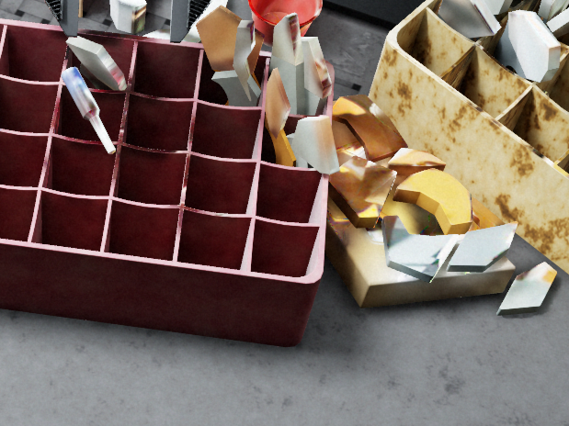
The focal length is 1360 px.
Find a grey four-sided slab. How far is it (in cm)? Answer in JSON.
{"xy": [475, 253], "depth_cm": 134.4}
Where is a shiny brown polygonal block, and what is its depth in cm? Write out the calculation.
Position in the image: (370, 182)
Opposite edges: (345, 216), (369, 160)
Size in the image = √((369 - 345)² + (216 - 160)²) = 61 px
Physical size ≈ 6.6 cm
Depth = focal length · physical size / size in the image = 1360 · 6.6 / 61 = 147.1 cm
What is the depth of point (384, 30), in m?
1.587
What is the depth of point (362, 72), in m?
1.551
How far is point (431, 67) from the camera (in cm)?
149.4
